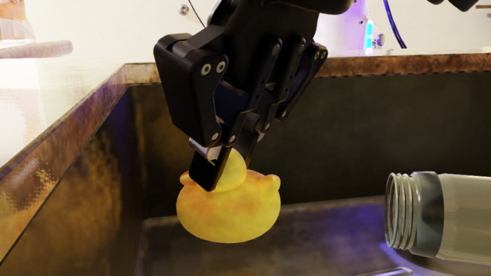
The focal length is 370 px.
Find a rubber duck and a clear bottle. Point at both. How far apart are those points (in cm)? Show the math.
Rubber duck: at (239, 189), depth ≈ 24.6 cm
Clear bottle: at (456, 231), depth ≈ 27.1 cm
Offset in the image plane ≈ 16.1 cm
Depth offset = 27.1 − 24.6 = 2.5 cm
Distance = √(offset in the image plane² + depth offset²) = √(16.1² + 2.5²) = 16.3 cm
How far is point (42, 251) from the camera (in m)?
0.106
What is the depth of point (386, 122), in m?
0.376
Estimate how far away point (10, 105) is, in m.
0.153
